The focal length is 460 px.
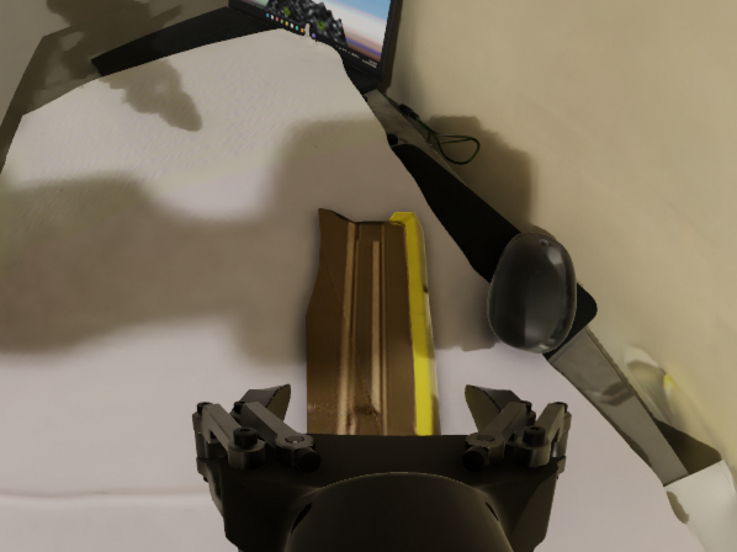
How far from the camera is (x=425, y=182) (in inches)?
14.70

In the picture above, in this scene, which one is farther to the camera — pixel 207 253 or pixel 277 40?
pixel 277 40

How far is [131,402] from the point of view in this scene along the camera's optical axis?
25.0 cm

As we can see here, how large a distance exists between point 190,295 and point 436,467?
9.19 inches

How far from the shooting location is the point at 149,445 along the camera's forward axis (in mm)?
235

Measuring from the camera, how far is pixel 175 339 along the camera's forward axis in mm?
278

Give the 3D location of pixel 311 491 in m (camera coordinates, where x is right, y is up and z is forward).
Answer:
(-0.013, -0.050, 0.099)

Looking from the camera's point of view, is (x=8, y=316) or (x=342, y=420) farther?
(x=8, y=316)

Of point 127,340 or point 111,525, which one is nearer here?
point 111,525

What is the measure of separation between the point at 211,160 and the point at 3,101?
1338 millimetres

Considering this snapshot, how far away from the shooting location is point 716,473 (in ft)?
0.727

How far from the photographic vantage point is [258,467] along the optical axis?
0.112m

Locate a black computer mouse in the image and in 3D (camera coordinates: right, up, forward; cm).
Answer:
(537, 277), at (10.5, -0.2, 27.5)

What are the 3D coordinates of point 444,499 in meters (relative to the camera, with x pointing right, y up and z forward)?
(0.014, -0.042, 0.079)

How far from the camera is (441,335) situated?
11.25 inches

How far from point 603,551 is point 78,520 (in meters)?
0.283

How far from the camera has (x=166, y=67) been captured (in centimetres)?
48.2

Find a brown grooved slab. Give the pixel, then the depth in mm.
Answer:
(383, 380), 259 mm

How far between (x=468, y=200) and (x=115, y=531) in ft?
1.110
